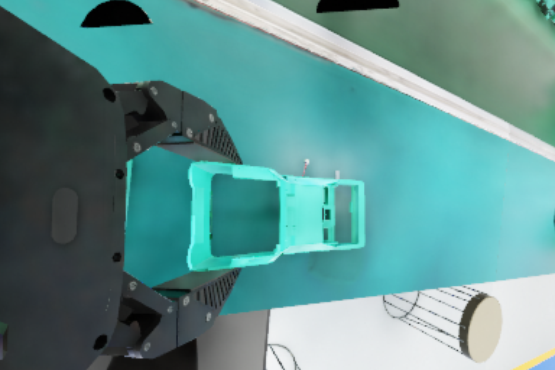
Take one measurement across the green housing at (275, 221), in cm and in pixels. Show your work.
Actual span ≈ 7.0 cm
Endpoints: (275, 260), (277, 172)
Span in the image = √((277 − 275)² + (260 − 172)²) = 88 px
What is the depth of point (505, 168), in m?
0.499
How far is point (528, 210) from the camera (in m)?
0.560
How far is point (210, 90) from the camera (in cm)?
22.7
